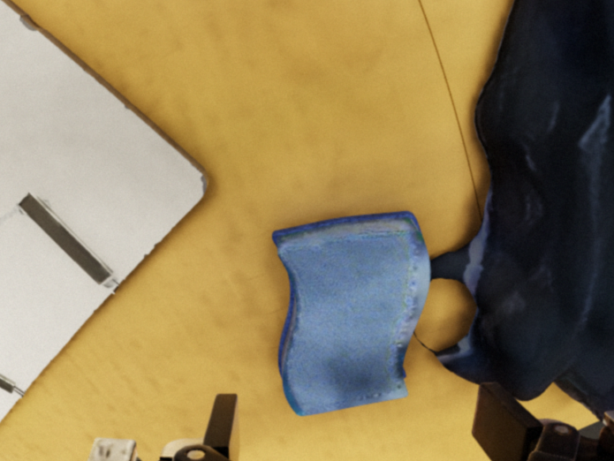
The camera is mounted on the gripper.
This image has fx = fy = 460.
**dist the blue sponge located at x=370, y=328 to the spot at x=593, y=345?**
My estimate is 0.117 metres.

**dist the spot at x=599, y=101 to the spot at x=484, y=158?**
My estimate is 0.073 metres.

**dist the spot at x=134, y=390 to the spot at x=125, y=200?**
My estimate is 0.134 metres.

